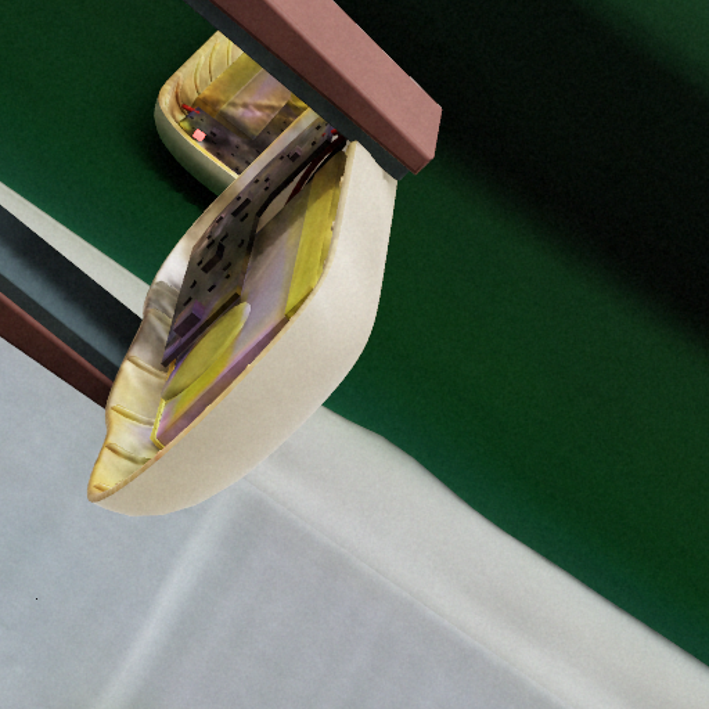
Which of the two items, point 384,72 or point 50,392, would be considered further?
point 50,392

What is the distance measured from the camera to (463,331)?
2.993ft

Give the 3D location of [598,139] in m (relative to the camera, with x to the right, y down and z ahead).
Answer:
(0.079, -0.070, 1.032)

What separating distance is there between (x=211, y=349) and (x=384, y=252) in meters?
0.032

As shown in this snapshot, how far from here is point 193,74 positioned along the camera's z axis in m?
0.905

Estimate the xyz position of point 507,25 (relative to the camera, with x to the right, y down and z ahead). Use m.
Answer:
(0.050, -0.108, 1.051)

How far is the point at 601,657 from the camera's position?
818 millimetres

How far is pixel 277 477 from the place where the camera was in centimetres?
79.8

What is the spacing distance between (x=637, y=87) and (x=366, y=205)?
580 millimetres

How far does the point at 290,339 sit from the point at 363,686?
0.991ft

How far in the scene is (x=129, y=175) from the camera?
34.54 inches

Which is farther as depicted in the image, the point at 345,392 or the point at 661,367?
the point at 661,367

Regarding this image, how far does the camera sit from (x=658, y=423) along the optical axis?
36.78 inches

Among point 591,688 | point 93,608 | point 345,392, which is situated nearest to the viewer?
point 93,608

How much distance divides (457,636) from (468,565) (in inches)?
1.02

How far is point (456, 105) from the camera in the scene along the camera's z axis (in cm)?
99.8

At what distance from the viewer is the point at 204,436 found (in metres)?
0.478
